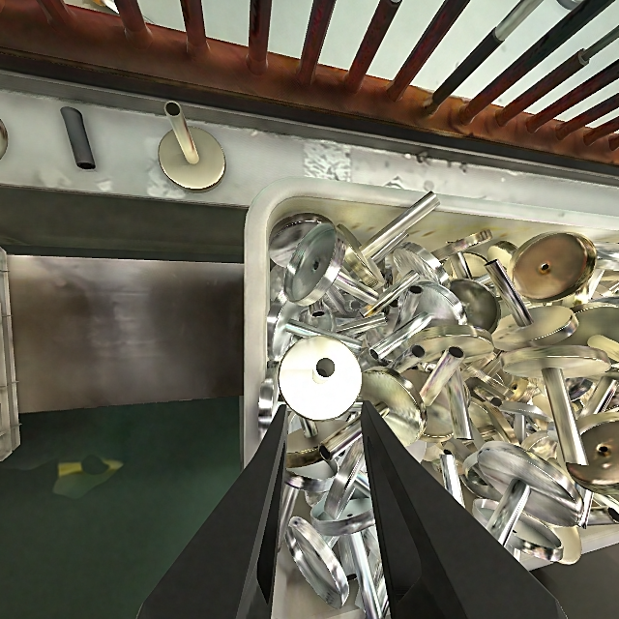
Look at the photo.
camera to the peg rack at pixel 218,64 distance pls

9.4 in

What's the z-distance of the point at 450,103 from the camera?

11.8 in

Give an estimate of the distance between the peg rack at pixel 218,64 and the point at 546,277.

14.7 in

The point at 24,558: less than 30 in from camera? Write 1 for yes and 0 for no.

0

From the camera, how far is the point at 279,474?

4.1 in

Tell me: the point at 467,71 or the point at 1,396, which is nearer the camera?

the point at 467,71

